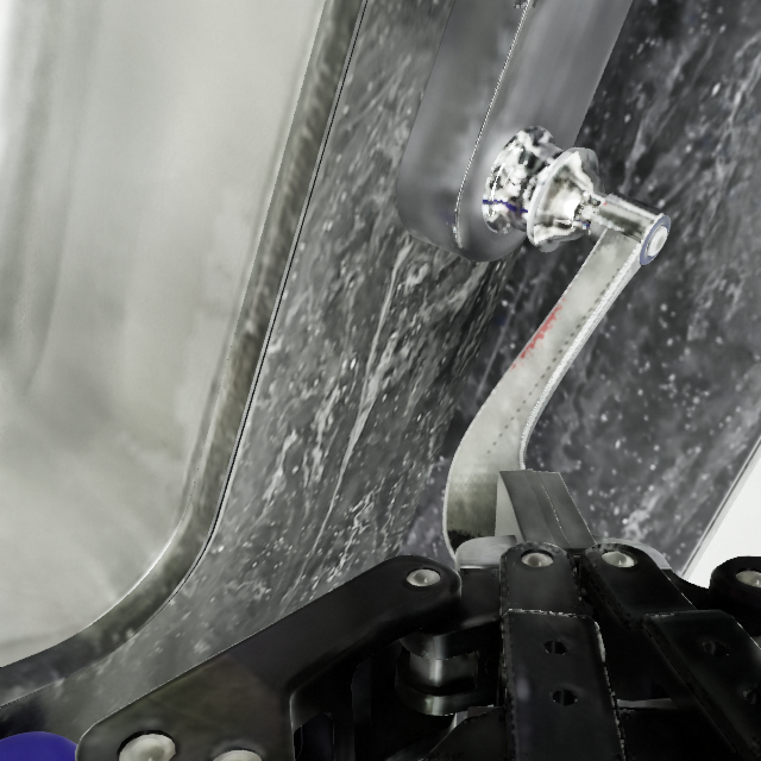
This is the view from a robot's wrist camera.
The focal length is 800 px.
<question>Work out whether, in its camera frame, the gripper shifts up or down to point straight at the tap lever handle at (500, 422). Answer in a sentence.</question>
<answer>In this camera frame, the fingers aim at the tap lever handle once they move up.</answer>
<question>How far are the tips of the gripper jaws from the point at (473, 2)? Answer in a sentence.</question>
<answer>The Euclidean distance from the gripper fingertips to the point at (473, 2) is 12.8 centimeters.</answer>
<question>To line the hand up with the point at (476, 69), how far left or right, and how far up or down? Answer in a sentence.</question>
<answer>Lining the jaws up with the point at (476, 69) requires a translation of 0.8 centimeters to the left and 9.5 centimeters up.</answer>
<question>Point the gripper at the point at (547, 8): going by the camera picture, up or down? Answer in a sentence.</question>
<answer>The gripper, to aim squarely at the point at (547, 8), must move in the image up.</answer>
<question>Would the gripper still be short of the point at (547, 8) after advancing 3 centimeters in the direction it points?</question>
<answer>yes</answer>
